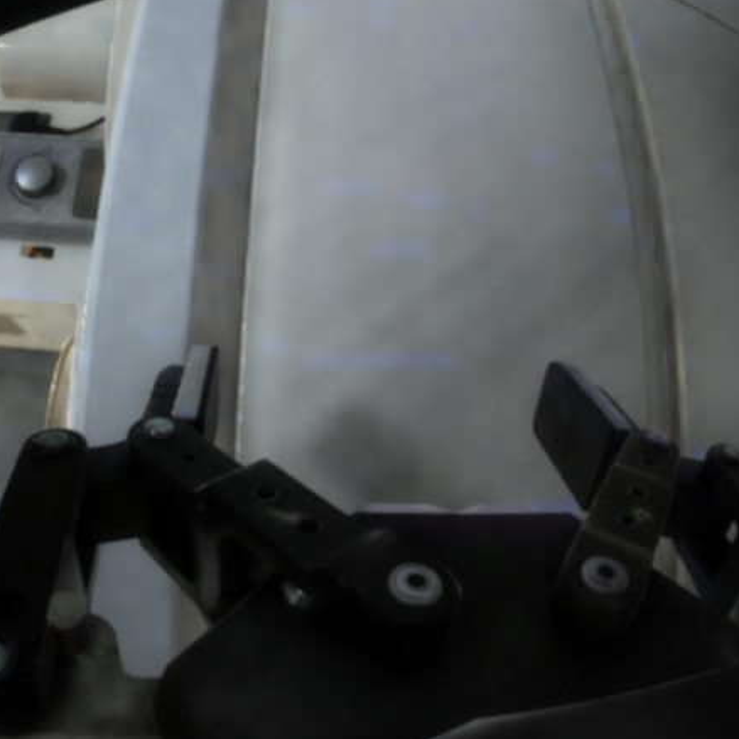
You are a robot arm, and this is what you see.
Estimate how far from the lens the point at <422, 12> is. ~0.249 m
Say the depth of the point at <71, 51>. ~0.316 m
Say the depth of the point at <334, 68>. ~0.228 m
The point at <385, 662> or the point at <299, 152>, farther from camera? the point at <299, 152>
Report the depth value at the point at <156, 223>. ~0.193 m
